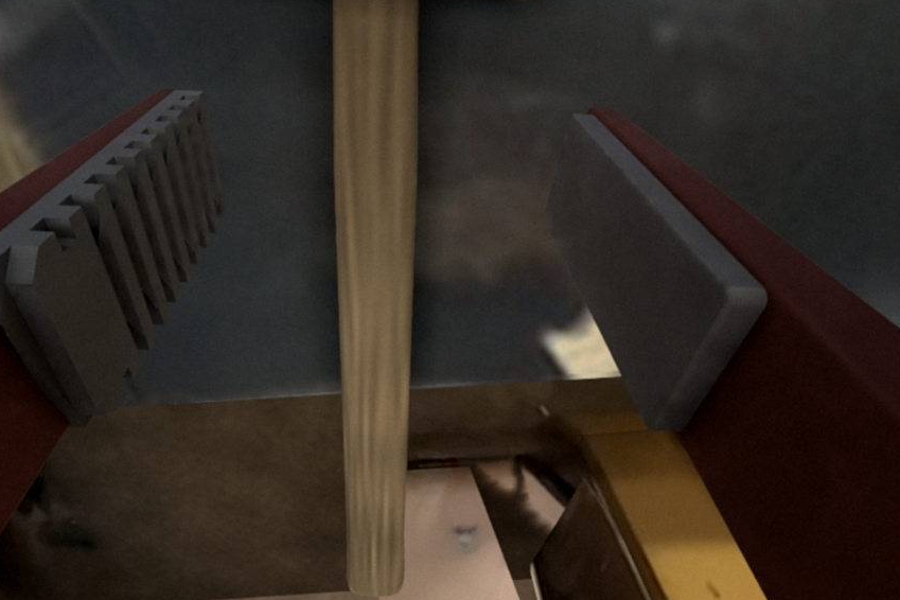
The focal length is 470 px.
- fingertips → the spot at pixel 165,341: 15 centimeters.
